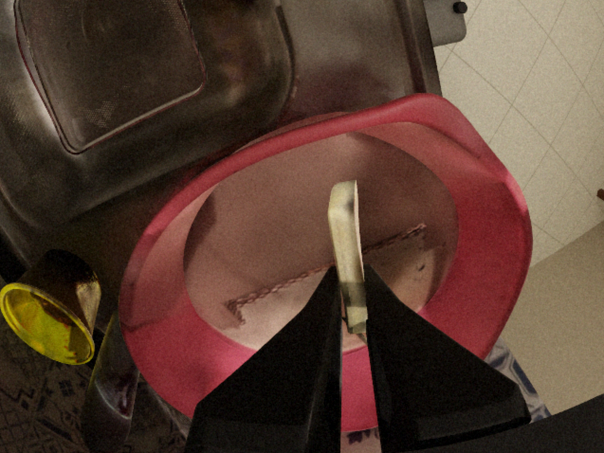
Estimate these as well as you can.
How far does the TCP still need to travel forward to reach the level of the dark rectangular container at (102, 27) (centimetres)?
26.0 cm.
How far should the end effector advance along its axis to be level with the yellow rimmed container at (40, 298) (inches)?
2.9 in.
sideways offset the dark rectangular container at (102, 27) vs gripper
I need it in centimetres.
Left 29.6 cm.
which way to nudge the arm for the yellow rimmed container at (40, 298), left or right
Left.
